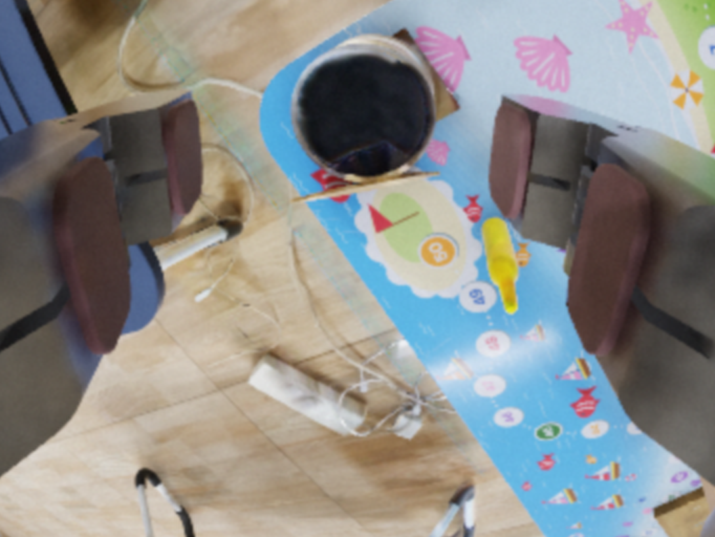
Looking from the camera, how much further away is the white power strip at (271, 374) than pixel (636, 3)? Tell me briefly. 527 mm.
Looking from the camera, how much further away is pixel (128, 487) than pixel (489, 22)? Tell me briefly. 880 mm.
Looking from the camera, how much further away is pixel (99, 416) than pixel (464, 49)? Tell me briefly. 703 mm.
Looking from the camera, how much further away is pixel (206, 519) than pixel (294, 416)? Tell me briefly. 296 mm.
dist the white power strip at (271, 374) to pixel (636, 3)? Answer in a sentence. I'd say 641 mm.
